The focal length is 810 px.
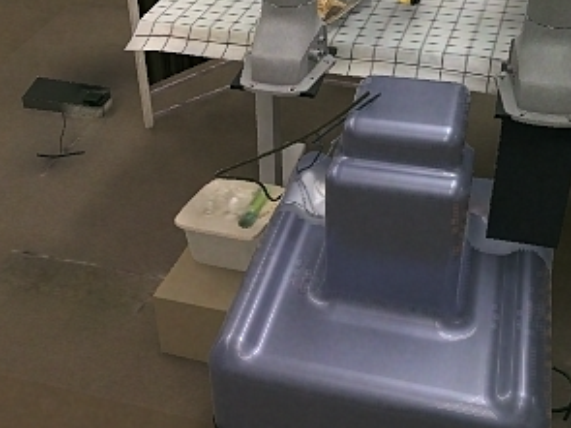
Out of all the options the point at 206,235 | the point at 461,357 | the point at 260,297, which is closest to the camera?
the point at 461,357

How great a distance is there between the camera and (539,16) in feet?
4.705

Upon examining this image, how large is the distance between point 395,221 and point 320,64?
1.249 ft

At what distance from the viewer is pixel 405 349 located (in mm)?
1515

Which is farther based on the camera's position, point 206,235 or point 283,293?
point 206,235

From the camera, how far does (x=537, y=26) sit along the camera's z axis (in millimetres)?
1446

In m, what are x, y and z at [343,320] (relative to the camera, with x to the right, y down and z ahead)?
(0.109, 0.201, 1.573)

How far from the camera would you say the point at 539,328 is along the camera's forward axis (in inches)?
60.42

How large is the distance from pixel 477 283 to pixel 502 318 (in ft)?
0.335

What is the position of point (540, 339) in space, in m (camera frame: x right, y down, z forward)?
(0.459, 0.225, 1.518)

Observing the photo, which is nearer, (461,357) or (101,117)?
(461,357)

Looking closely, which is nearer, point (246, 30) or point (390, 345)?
point (390, 345)

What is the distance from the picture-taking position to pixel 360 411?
1470 mm

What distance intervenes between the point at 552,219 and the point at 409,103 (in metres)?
0.420

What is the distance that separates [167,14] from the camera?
6.144 ft

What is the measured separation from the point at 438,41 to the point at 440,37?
0.064 feet

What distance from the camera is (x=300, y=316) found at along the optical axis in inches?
62.37

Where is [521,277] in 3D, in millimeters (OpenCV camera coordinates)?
(459, 123, 1630)

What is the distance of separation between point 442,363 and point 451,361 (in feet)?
0.060

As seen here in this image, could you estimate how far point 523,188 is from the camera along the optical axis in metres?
1.627

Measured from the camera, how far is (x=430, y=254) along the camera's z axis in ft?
4.823

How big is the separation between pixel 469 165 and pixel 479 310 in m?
0.306

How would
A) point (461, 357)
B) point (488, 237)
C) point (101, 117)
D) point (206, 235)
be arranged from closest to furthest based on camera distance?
point (461, 357)
point (488, 237)
point (206, 235)
point (101, 117)
